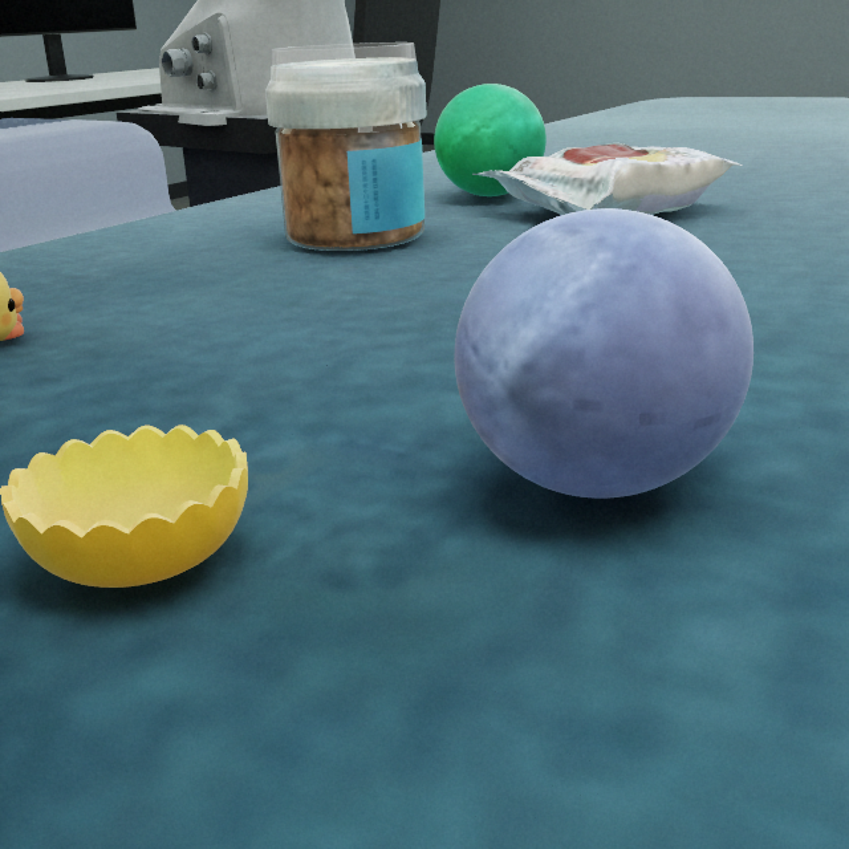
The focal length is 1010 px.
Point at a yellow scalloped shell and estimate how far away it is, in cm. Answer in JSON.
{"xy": [102, 490], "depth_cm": 21.7}
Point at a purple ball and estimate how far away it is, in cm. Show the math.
Position in the image: (621, 388)
Edge pixels: (498, 458), (709, 248)
Size in the image = √((709 - 498)² + (458 - 248)²) = 298 px
Actual size ≈ 5.9 cm
Depth = focal length × actual size / size in the image = 1010 × 5.9 / 298 = 20.0 cm
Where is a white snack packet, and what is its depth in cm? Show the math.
Position in the image: (596, 177)
Edge pixels: (495, 179), (717, 179)
Size in the image = 717 - 495 = 222 px
Actual size ≈ 11.2 cm
Depth = focal length × actual size / size in the image = 1010 × 11.2 / 222 = 51.0 cm
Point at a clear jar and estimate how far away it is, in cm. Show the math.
Position in the image: (361, 186)
Edge pixels: (281, 190), (423, 183)
Size in the image = √((423 - 281)² + (190 - 183)²) = 142 px
Actual size ≈ 6.6 cm
Depth = focal length × actual size / size in the image = 1010 × 6.6 / 142 = 46.9 cm
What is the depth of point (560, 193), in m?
0.493
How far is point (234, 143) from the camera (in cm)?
84.4
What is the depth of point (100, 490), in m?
0.217
